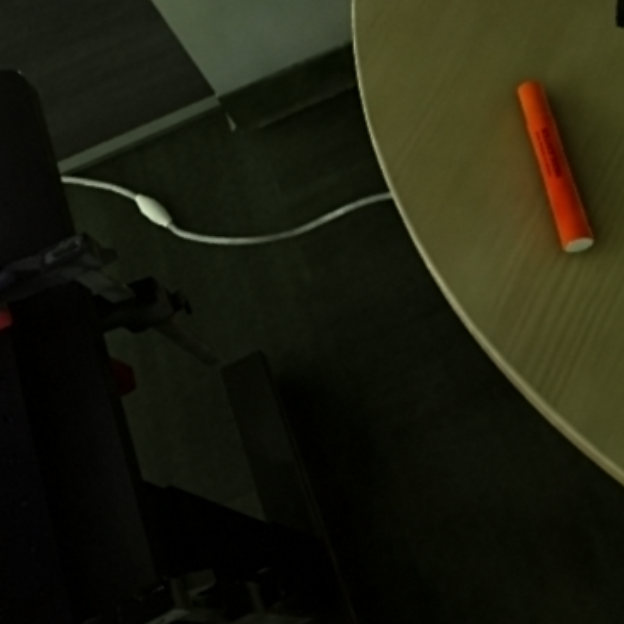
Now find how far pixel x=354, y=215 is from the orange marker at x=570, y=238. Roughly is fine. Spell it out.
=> Three feet.
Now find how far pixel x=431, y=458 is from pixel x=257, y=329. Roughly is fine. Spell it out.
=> One foot.
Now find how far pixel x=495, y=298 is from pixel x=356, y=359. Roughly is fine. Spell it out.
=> Three feet.
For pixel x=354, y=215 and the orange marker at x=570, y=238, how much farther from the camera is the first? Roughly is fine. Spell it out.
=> Three feet.
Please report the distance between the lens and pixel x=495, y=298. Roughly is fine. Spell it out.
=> Two feet.
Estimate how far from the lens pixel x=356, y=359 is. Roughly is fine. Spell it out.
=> Four feet.
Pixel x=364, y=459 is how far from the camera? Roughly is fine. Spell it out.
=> Four feet.
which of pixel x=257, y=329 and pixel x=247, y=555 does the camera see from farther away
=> Pixel x=257, y=329.
